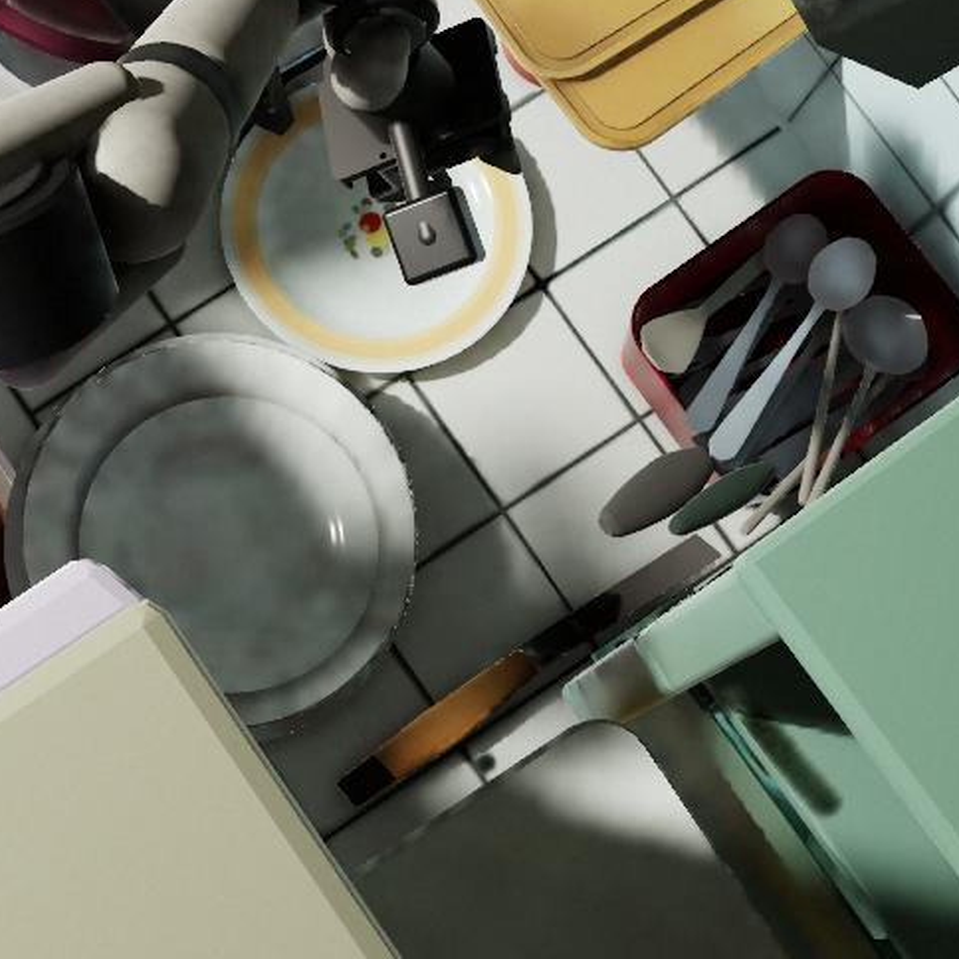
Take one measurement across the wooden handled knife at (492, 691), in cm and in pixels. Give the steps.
Actual span ≈ 28.5 cm
Edges: (344, 794), (707, 542)
Apparent span = √((707 − 344)² + (794 − 542)²) = 442 px
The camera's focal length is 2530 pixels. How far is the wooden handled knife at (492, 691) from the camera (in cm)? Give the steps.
Distance = focal length × actual span / apparent span = 2530 × 28.5 / 442 = 163.1 cm
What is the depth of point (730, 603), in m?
1.13
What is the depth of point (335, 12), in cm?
124.5
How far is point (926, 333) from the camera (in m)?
1.63
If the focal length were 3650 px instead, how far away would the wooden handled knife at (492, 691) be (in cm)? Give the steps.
Distance = focal length × actual span / apparent span = 3650 × 28.5 / 442 = 235.4 cm
